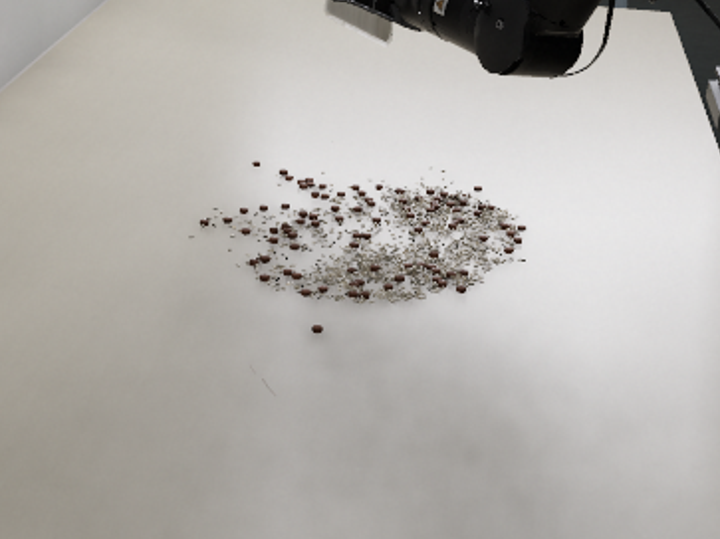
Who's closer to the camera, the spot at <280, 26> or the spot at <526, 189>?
spot at <526, 189>

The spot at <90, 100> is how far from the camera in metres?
1.39

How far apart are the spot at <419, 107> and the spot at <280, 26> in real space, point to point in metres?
0.32

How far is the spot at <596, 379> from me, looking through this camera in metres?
0.91

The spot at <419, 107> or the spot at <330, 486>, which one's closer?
spot at <330, 486>

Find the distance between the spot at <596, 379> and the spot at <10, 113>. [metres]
0.68

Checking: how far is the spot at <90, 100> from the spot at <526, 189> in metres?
0.45

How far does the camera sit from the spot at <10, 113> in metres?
1.35

